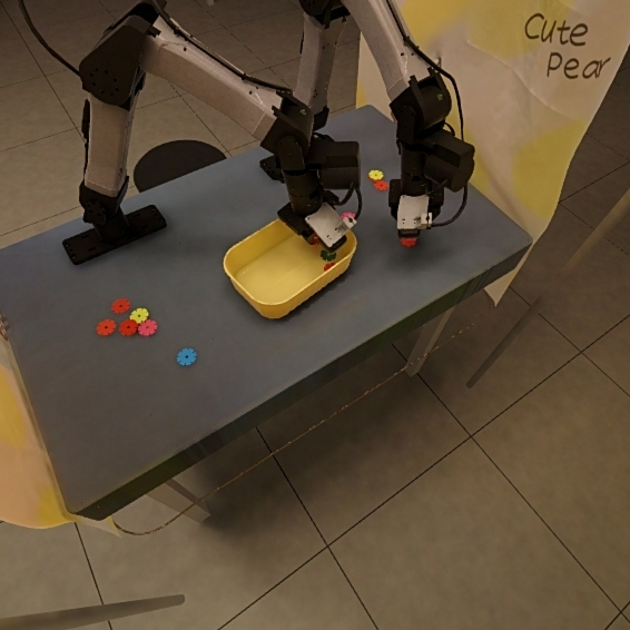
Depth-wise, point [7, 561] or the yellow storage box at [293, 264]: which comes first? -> The yellow storage box at [293, 264] is closer to the camera.
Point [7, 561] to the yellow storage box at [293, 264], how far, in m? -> It comes to 1.22 m.
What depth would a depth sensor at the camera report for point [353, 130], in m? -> The camera is 1.10 m from point [353, 130].
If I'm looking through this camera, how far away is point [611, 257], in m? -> 1.88 m or so.
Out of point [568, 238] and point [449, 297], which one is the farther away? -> point [568, 238]
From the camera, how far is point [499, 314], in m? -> I'd say 1.70 m.
